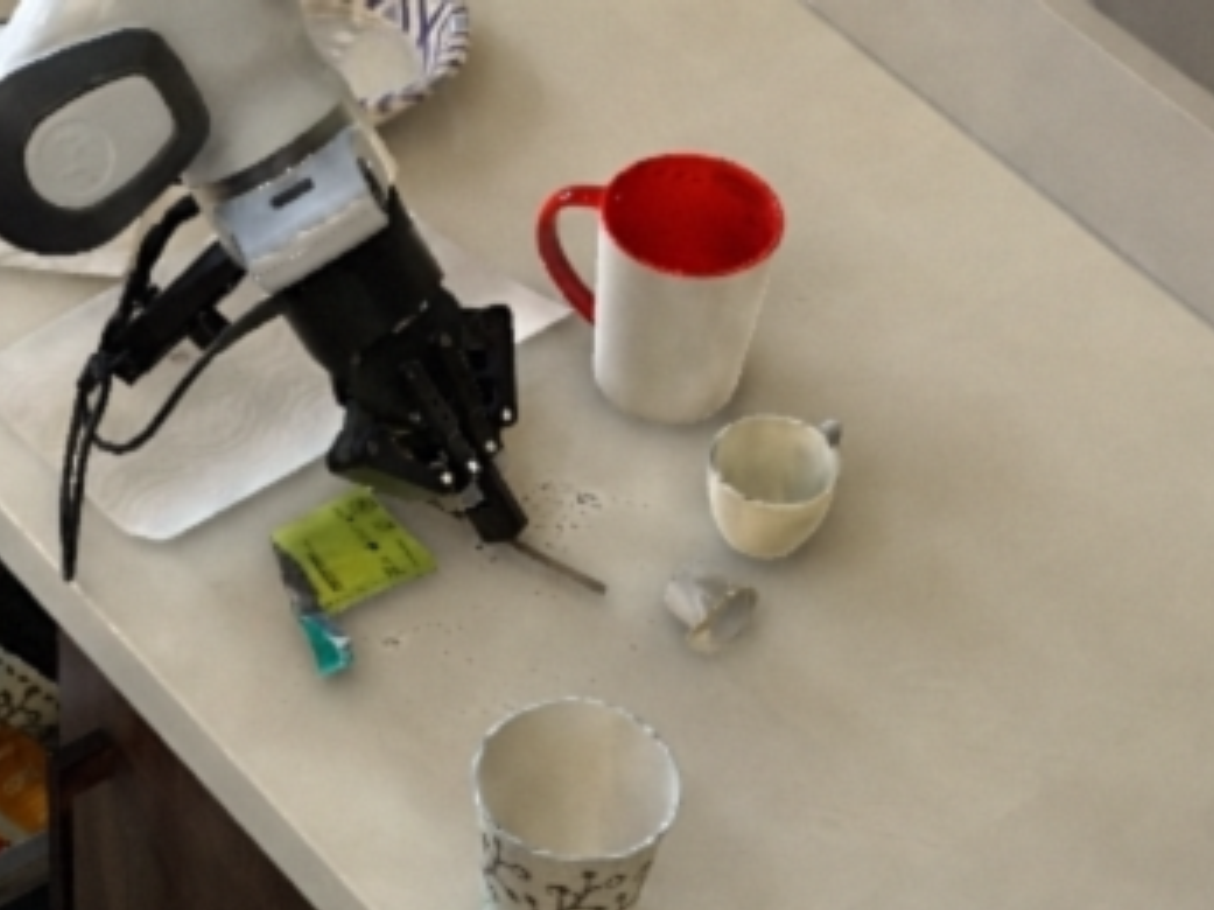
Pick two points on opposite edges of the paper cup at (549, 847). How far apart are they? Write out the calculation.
Real span ≈ 7.5 cm
Edges: (480, 847), (656, 847)
Apparent span = 656 − 480 = 176 px
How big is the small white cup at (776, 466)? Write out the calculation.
Real span ≈ 6.9 cm
Edges: (776, 417), (776, 556)
Apparent span = 556 − 417 = 139 px
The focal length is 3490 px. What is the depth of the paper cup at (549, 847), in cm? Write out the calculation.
Depth = focal length × real span / apparent span = 3490 × 7.5 / 176 = 148.7 cm
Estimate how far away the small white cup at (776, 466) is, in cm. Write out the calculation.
Depth = focal length × real span / apparent span = 3490 × 6.9 / 139 = 173.2 cm
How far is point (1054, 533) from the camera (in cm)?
170.9
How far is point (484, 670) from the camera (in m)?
1.65
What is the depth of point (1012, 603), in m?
1.68
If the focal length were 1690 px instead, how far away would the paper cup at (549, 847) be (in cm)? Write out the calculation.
Depth = focal length × real span / apparent span = 1690 × 7.5 / 176 = 72.0 cm
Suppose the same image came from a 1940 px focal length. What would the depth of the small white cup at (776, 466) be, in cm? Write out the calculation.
Depth = focal length × real span / apparent span = 1940 × 6.9 / 139 = 96.3 cm
